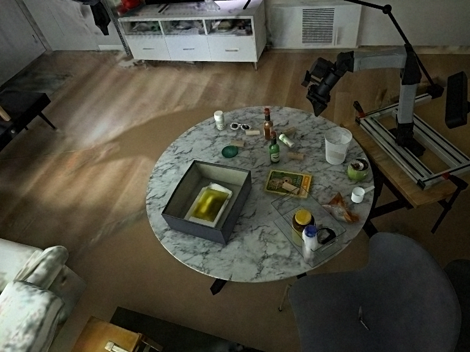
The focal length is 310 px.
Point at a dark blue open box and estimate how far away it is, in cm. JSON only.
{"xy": [234, 182], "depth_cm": 142.1}
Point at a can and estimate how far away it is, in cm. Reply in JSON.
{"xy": [352, 173], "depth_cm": 133.5}
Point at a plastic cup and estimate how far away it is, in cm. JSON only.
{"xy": [338, 137], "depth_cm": 141.8}
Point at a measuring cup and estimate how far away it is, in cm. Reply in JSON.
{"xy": [358, 196], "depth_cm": 123.9}
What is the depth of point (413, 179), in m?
1.340
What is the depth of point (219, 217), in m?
1.307
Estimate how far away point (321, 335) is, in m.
1.226
